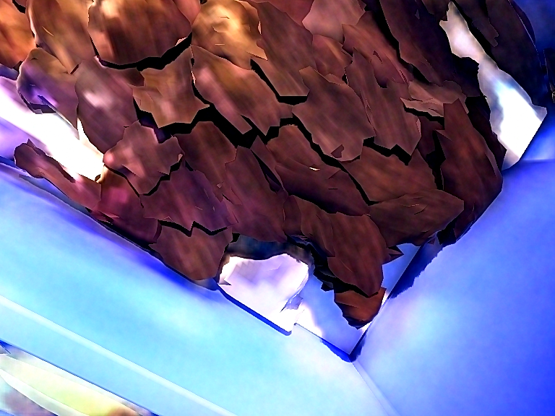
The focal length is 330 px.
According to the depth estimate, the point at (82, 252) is 19.7cm from the camera.
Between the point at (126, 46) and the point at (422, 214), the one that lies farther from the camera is the point at (422, 214).
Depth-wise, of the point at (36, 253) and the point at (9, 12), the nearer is the point at (36, 253).
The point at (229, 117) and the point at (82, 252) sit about 13.1cm from each other.
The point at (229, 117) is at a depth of 24.4cm.
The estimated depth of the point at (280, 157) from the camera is 26.3cm.
